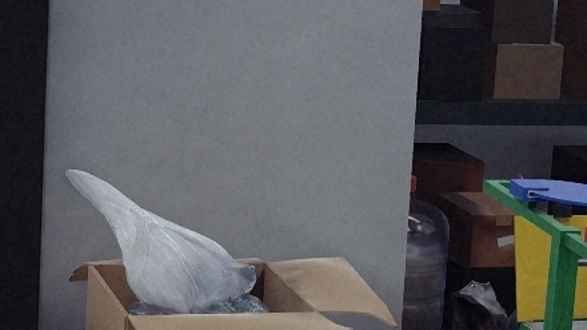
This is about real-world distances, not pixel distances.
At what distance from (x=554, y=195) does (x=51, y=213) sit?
0.750 metres

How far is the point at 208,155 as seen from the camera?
2777 mm

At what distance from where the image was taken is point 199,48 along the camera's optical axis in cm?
274.5

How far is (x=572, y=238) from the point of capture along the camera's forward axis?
7.386 ft

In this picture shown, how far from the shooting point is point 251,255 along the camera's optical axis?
9.257 ft

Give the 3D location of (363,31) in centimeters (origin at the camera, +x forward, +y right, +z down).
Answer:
(280.4, 10.1, -19.2)

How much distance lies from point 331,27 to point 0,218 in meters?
0.631

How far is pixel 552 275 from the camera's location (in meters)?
2.294

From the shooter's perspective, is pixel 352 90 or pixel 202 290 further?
pixel 352 90

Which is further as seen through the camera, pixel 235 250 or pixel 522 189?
pixel 235 250

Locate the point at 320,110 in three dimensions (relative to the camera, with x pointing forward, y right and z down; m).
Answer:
(2.809, 0.039, -0.079)

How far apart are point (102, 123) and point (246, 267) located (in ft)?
0.976

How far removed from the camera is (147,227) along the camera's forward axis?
251.5cm

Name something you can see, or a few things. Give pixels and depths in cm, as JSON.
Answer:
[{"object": "stand", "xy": [558, 290], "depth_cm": 228.8}, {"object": "blue oval disc", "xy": [579, 198], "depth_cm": 237.5}, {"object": "milky plastic bag", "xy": [200, 274], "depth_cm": 256.5}]

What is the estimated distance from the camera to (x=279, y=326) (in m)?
2.334

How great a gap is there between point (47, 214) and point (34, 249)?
7.0 centimetres

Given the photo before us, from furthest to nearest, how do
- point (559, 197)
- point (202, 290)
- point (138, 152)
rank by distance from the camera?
point (138, 152) > point (202, 290) > point (559, 197)

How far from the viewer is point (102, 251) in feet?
9.061
